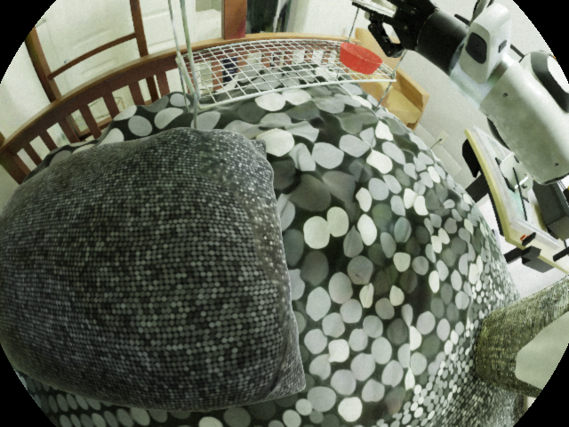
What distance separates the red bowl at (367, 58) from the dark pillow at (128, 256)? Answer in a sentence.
The actual distance between the red bowl at (367, 58) and the dark pillow at (128, 256) is close to 68.6 centimetres.

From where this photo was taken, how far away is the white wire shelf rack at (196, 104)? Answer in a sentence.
From the viewpoint of this photo, the white wire shelf rack at (196, 104) is 29.9 centimetres away.

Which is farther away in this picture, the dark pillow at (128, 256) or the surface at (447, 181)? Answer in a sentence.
For the dark pillow at (128, 256) versus the surface at (447, 181), the deeper object is the surface at (447, 181).

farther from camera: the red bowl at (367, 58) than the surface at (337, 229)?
Yes.

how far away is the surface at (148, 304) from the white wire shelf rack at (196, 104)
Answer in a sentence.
The surface at (148, 304) lies at a distance from the white wire shelf rack at (196, 104) of about 29.6 centimetres.

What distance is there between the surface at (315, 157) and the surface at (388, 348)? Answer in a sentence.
The segment joining the surface at (315, 157) and the surface at (388, 348) has a length of 42.0 centimetres.

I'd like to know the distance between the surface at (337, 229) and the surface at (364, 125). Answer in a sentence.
distance from the surface at (337, 229) to the surface at (364, 125) is roughly 35.6 centimetres

